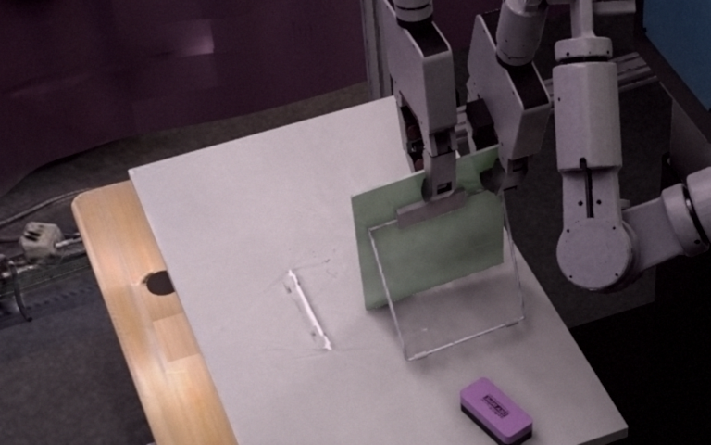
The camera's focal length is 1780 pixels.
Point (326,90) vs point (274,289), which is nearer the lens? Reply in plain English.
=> Pretty sure it's point (274,289).
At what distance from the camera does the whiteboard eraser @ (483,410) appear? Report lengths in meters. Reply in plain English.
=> I'd say 2.40 metres.
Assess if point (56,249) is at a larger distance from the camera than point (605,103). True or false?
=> True.
